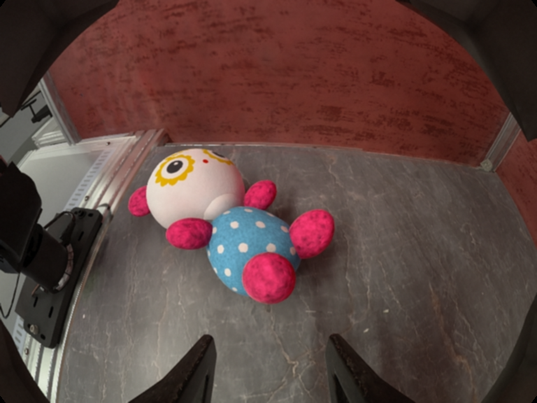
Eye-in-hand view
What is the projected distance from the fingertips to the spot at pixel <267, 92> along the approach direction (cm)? 31.1 centimetres
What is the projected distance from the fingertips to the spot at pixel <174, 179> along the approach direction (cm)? 12.3 centimetres
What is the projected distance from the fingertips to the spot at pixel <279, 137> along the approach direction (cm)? 36.2 centimetres
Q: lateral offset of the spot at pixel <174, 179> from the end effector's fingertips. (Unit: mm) 85 millimetres left
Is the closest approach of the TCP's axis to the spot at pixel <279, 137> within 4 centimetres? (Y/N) N
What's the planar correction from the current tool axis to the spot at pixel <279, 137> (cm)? 1.7 centimetres right; 7.6 centimetres up
